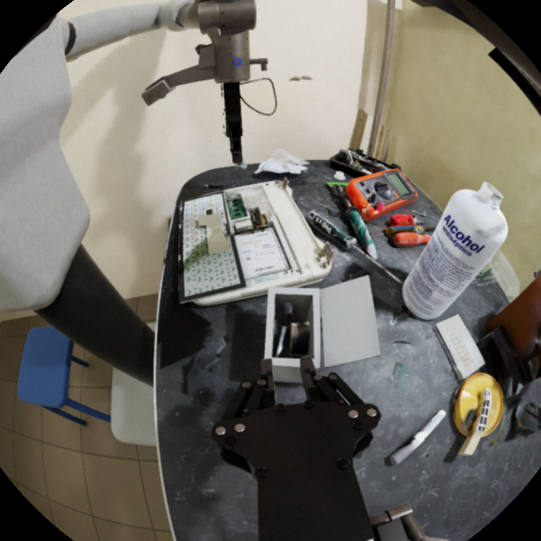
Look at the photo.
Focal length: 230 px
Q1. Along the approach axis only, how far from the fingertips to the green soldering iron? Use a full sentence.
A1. The green soldering iron lies ahead of the gripper tips, along the gripper axis, by 270 mm.

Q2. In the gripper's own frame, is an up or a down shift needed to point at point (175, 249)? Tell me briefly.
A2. Move up.

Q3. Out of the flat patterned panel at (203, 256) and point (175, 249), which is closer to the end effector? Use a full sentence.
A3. Of the flat patterned panel and point (175, 249), the manipulator's fingertips sit nearer to the flat patterned panel.

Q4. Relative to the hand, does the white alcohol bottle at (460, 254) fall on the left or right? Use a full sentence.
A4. The white alcohol bottle at (460, 254) is positioned to the gripper's right.

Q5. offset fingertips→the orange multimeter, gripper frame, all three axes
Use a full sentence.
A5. The displacement from the fingertips to the orange multimeter in the end-effector frame is 243 mm to the right, 162 mm up and 314 mm forward.

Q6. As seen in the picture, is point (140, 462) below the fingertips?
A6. Yes.

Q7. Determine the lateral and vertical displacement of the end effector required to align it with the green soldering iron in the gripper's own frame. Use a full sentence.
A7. The end effector points straight at the green soldering iron after shifting 161 mm to the right and 92 mm up.

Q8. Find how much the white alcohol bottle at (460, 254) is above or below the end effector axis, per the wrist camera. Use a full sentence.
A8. The tool-frame vertical offset from the gripper line to the white alcohol bottle at (460, 254) comes out to 79 mm up.

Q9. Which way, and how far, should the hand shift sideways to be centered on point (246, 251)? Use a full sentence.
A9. The side-to-side move that centers the gripper on point (246, 251) is 41 mm to the left.

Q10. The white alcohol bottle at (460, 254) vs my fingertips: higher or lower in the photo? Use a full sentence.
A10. In the photo, the white alcohol bottle at (460, 254) appears higher than the fingertips.

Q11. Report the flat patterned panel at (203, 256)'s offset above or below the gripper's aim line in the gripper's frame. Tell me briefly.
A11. Move 43 mm up.

